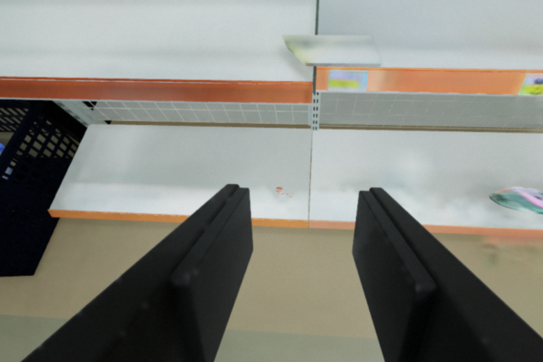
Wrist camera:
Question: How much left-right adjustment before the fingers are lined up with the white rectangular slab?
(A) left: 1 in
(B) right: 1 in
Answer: (B) right: 1 in

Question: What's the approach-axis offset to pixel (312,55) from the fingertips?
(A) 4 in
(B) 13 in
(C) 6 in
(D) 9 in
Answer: (B) 13 in

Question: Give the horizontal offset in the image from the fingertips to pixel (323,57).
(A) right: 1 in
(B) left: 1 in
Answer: (A) right: 1 in

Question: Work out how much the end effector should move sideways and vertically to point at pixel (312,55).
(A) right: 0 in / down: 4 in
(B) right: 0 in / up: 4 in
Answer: (B) right: 0 in / up: 4 in

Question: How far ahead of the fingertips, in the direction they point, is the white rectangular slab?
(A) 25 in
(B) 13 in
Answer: (B) 13 in

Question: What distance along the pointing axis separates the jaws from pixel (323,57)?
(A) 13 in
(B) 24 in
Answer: (A) 13 in

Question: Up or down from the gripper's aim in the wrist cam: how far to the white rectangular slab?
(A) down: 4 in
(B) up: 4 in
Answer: (B) up: 4 in

